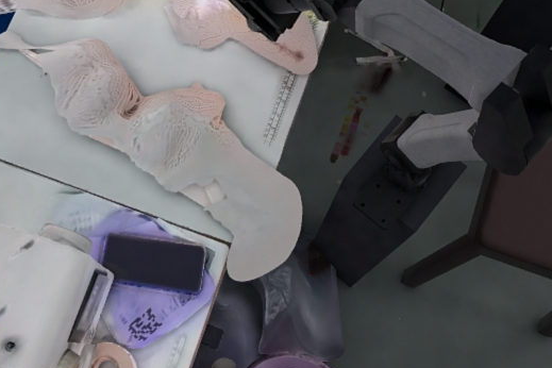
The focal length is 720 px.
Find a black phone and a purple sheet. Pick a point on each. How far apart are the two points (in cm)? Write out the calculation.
Black phone: at (141, 253), depth ≈ 114.0 cm
Purple sheet: at (128, 304), depth ≈ 112.9 cm
Difference in the image plane ≈ 8.1 cm
Depth difference = 114.0 − 112.9 = 1.1 cm
Total distance = √(difference in the image plane² + depth difference²) = √(8.1² + 1.1²) = 8.2 cm
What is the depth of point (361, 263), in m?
1.563
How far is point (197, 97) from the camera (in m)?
1.197
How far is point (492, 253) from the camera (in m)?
1.451
